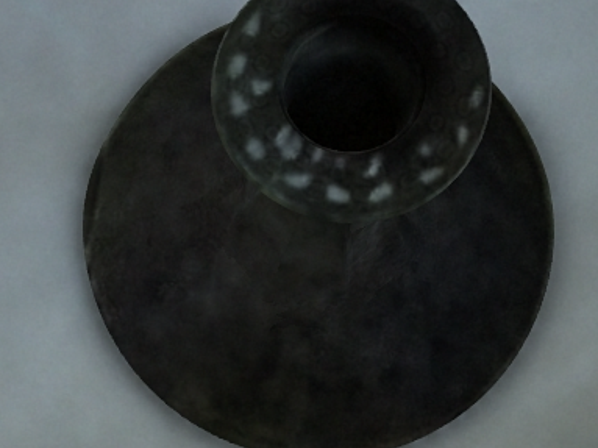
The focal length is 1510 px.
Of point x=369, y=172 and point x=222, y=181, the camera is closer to point x=369, y=172.
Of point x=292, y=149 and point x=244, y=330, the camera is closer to point x=292, y=149.
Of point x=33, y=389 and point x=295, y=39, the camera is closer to point x=295, y=39.
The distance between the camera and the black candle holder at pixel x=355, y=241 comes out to 11.0 inches.
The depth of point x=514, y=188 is 12.3 inches.
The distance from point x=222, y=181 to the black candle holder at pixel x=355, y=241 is 1.3 inches.
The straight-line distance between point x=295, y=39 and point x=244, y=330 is 3.4 inches.
